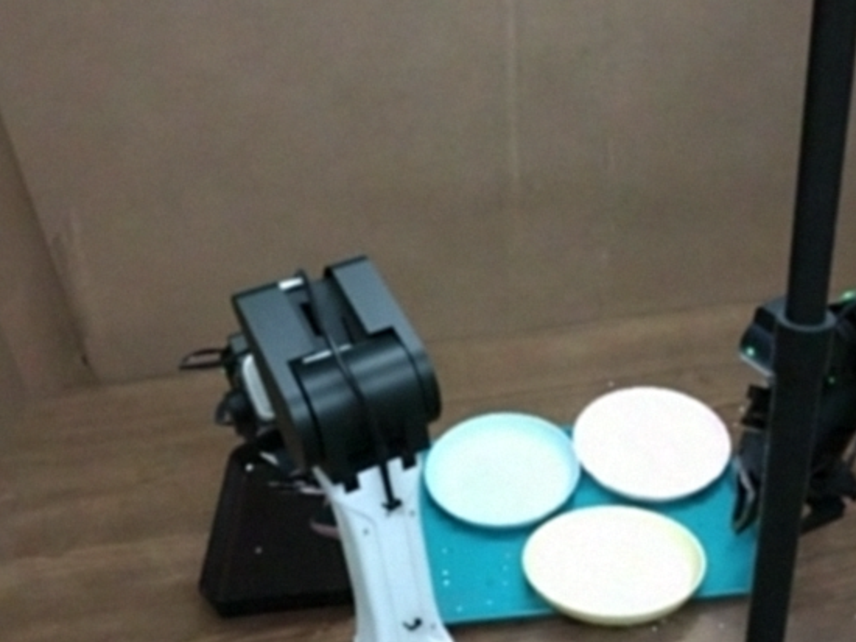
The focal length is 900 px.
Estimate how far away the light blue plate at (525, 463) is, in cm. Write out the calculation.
Actual size ≈ 18.4 cm
Edges: (424, 472), (578, 472)
Size in the image = 578 - 424 = 154 px
Depth = focal length · actual size / size in the image = 900 · 18.4 / 154 = 107.5 cm
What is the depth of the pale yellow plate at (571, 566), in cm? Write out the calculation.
Actual size ≈ 18.3 cm
Edges: (524, 565), (704, 565)
Size in the image = 704 - 524 = 180 px
Depth = focal length · actual size / size in the image = 900 · 18.3 / 180 = 91.5 cm
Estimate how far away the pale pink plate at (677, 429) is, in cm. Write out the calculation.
Actual size ≈ 18.4 cm
Edges: (574, 444), (729, 444)
Size in the image = 729 - 574 = 155 px
Depth = focal length · actual size / size in the image = 900 · 18.4 / 155 = 106.8 cm
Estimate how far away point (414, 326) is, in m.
1.373
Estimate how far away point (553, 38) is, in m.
1.169
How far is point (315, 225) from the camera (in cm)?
126.9
